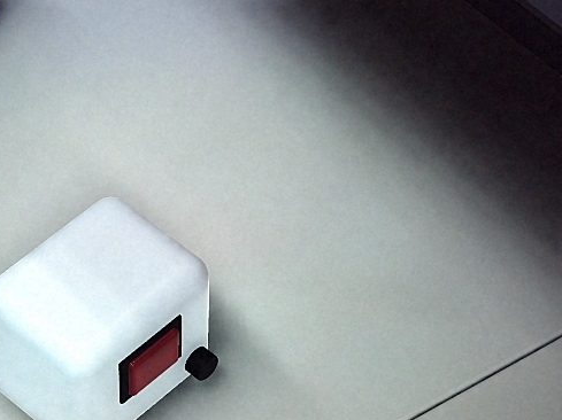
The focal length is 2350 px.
The depth at the white switch box at (60, 333) is 473 mm.
The white switch box at (60, 333) measures 51 mm across.
